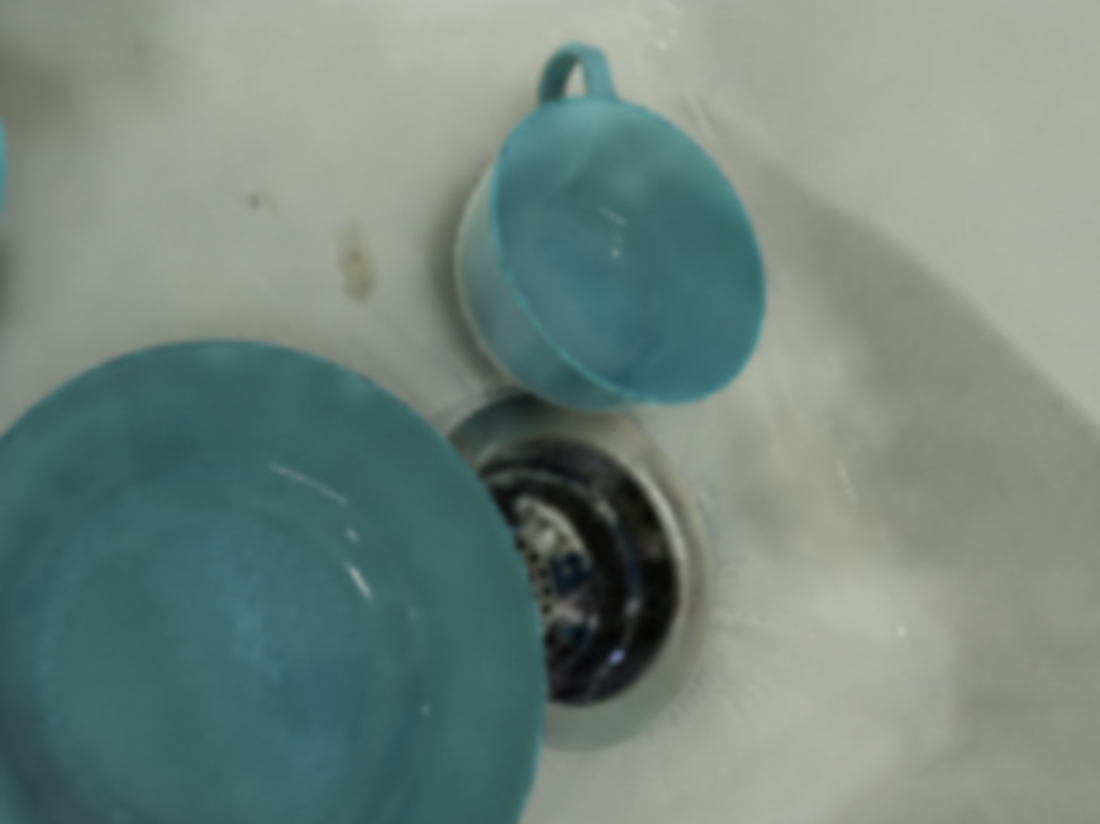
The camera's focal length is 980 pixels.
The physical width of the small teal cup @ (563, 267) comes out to 10 cm.
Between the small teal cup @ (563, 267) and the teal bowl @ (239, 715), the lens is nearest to the teal bowl.
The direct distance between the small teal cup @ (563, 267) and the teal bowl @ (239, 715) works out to 18 cm.
